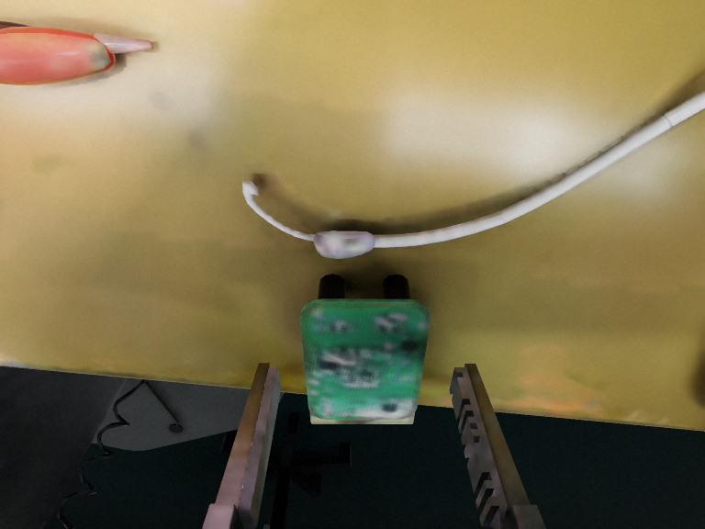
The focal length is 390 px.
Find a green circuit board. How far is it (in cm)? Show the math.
Position in the image: (379, 344)
Opposite edges: (302, 348), (425, 348)
Size in the image = 425 − 302 = 123 px
Real size ≈ 4.2 cm
Depth = focal length × real size / size in the image = 390 × 4.2 / 123 = 13.3 cm
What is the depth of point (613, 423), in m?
1.439
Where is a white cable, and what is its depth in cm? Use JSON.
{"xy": [324, 244], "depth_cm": 12.2}
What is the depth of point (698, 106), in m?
0.101
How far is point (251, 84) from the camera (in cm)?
10.4
